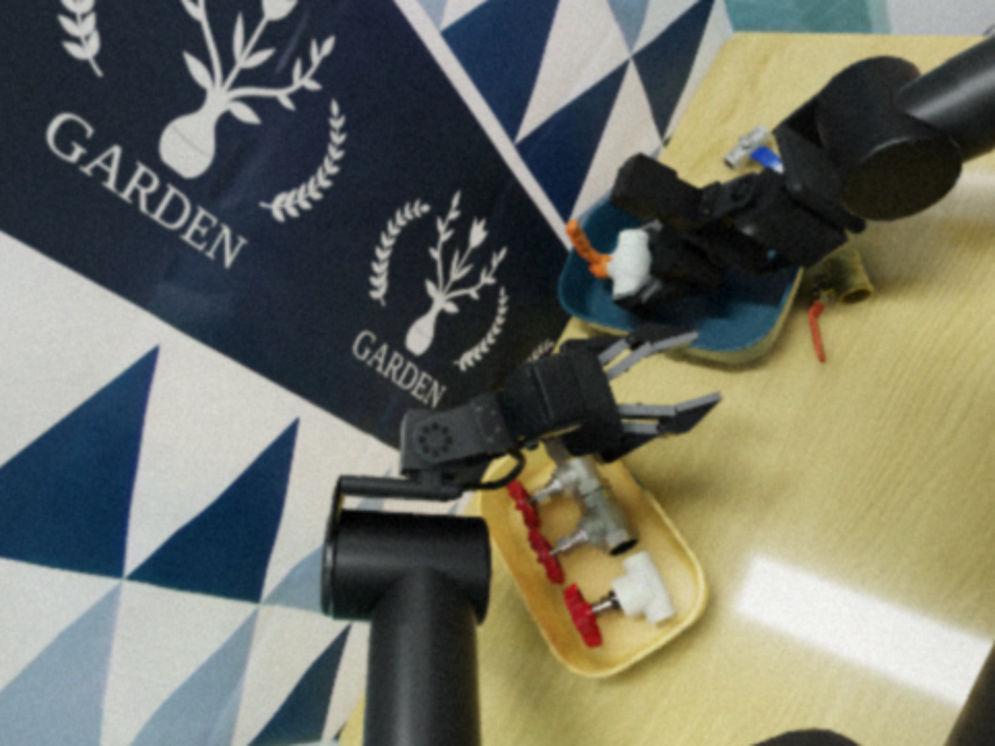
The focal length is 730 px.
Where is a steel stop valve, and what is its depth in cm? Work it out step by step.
Position in the image: (587, 476)
Edges: (517, 510), (595, 465)
Apparent span = √((595 - 517)² + (510 - 465)²) = 90 px
Actual span ≈ 9.7 cm
Distance = focal length × actual span / apparent span = 730 × 9.7 / 90 = 78.7 cm
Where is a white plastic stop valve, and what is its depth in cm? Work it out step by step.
Position in the image: (651, 587)
Edges: (574, 623), (662, 580)
Apparent span = √((662 - 574)² + (623 - 580)²) = 98 px
Actual span ≈ 9.5 cm
Distance = focal length × actual span / apparent span = 730 × 9.5 / 98 = 70.8 cm
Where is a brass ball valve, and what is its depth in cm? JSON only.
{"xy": [839, 269], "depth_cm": 71.7}
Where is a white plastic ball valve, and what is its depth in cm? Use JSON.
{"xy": [618, 263], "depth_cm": 80.5}
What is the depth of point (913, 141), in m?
0.515
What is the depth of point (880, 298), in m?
0.715
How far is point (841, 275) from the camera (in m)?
0.714
